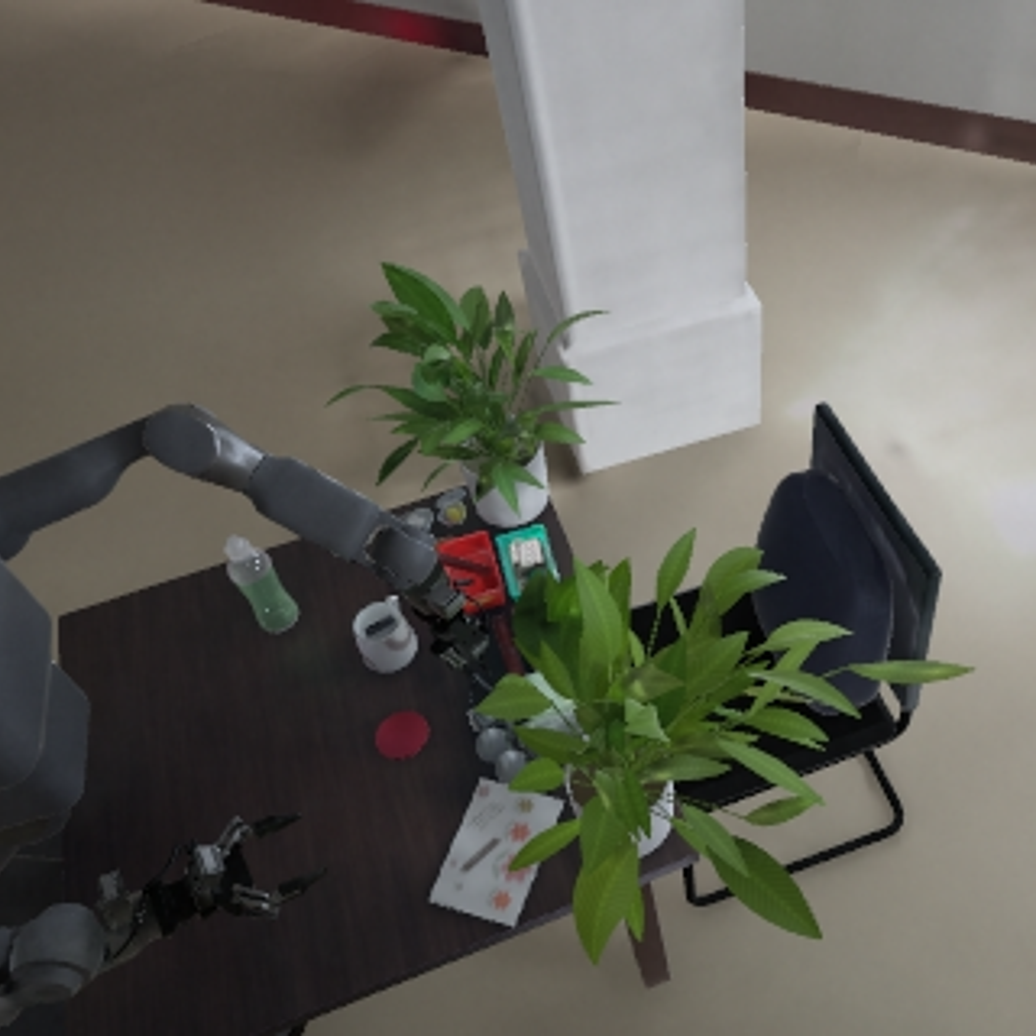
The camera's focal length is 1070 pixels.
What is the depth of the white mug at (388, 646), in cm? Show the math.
Physical span ≈ 12.5 cm
Edges: (369, 605), (399, 669)
Apparent span = √((399 - 369)² + (669 - 605)²) = 71 px
Distance from the camera = focal length × physical span / apparent span = 1070 × 12.5 / 71 = 188.4 cm
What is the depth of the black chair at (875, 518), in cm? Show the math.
Physical span ≈ 48.9 cm
Edges: (827, 401), (929, 650)
Apparent span = √((929 - 827)² + (650 - 401)²) = 269 px
Distance from the camera = focal length × physical span / apparent span = 1070 × 48.9 / 269 = 194.5 cm
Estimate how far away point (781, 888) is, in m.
1.323
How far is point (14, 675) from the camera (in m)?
1.425
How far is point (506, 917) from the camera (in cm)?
160.8
